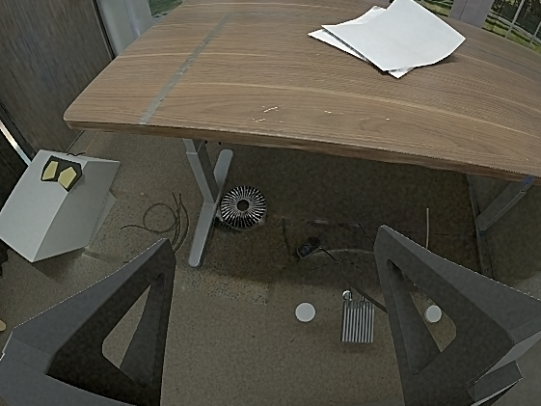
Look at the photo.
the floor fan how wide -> 206 mm.
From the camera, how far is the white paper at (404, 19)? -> 569 mm.
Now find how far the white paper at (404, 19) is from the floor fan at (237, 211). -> 964 mm.
